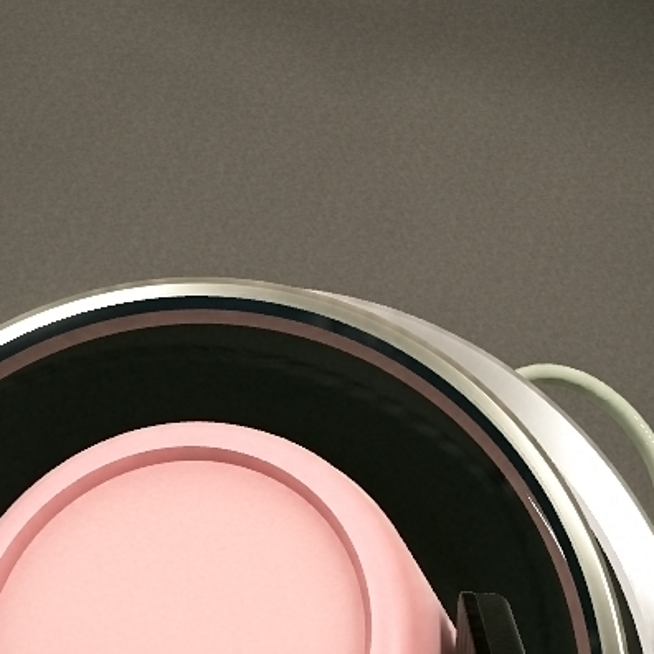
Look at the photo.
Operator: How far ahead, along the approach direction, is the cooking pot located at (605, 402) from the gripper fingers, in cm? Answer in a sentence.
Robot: The along-axis distance from the fingertips to the cooking pot located at (605, 402) works out to 20.2 centimetres.
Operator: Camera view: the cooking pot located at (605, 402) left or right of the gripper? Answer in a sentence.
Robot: The cooking pot located at (605, 402) is positioned to the gripper's right.
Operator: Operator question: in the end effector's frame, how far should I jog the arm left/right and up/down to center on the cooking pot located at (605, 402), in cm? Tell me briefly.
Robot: It's 9.8 centimetres right and 2.1 centimetres down.
